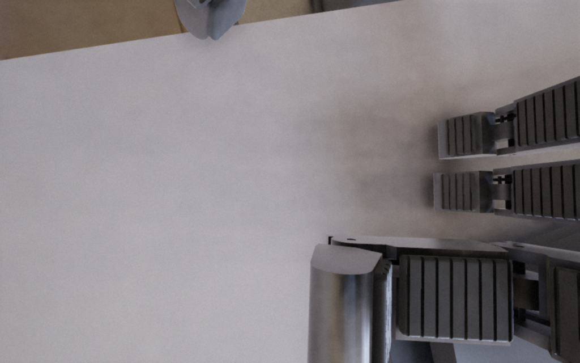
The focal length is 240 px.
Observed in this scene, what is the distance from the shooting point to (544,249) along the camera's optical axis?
70mm

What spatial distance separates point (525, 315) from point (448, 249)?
0.03 m

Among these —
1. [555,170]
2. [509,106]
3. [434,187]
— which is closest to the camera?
[555,170]

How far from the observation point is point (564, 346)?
2.20 inches

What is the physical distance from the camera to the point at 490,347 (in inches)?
4.25

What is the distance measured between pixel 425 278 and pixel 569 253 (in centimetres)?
4.3

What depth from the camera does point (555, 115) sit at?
0.311 ft

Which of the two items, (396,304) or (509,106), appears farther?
(509,106)

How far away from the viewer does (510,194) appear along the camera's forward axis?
12.1 centimetres

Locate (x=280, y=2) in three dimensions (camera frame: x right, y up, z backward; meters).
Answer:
(-0.021, 0.385, -0.518)

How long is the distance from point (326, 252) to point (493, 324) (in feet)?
0.15

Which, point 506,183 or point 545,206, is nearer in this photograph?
point 545,206

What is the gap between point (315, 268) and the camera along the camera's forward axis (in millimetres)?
47

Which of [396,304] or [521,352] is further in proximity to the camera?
[521,352]

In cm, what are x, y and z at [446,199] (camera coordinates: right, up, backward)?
(9.1, -1.0, -13.9)

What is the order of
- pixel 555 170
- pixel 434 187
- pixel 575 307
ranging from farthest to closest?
pixel 434 187
pixel 555 170
pixel 575 307

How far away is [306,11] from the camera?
0.53 metres

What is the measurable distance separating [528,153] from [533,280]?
0.276 ft

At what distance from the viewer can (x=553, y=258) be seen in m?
0.06

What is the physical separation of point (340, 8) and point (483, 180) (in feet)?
1.51

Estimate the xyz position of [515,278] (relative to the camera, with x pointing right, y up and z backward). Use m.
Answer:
(0.065, -0.028, -0.069)

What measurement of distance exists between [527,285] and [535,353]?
0.08 m

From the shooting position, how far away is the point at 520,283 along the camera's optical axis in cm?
6.9
